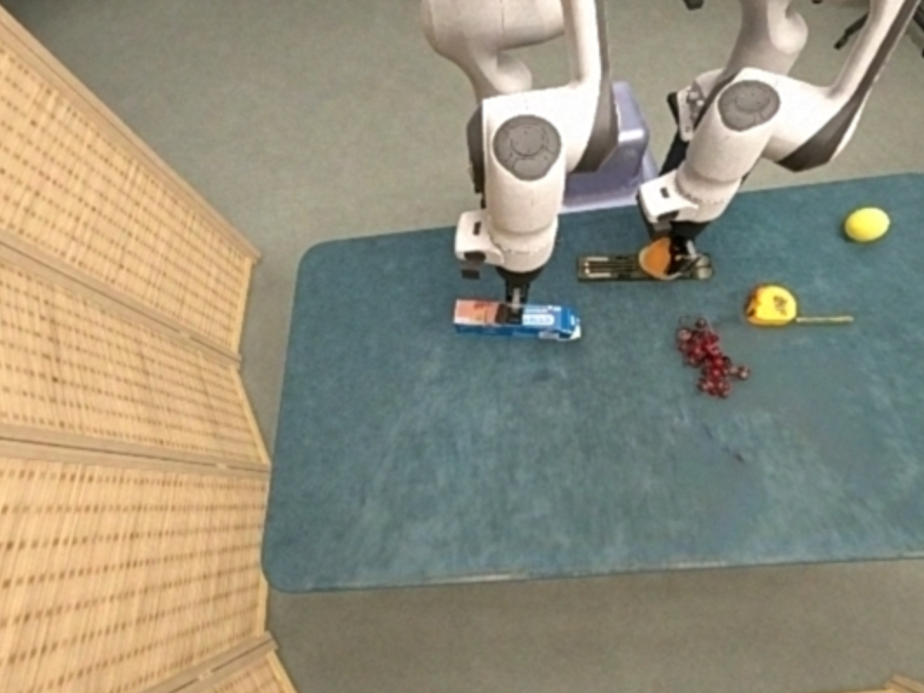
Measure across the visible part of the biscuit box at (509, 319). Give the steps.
Real size ≈ 23.2 cm
Edge pixels: (455, 316), (578, 324)
Size in pixels = √((578 - 455)² + (324 - 316)²) = 123 px
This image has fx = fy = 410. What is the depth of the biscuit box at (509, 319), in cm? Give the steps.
Distance from the camera = focal length × real size / size in pixels = 410 × 23.2 / 123 = 77.3 cm
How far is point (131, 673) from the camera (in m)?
0.86
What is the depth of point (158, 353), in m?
1.25
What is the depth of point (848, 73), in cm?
48.7
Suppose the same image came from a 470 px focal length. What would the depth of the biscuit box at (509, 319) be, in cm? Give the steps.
Distance from the camera = focal length × real size / size in pixels = 470 × 23.2 / 123 = 88.7 cm
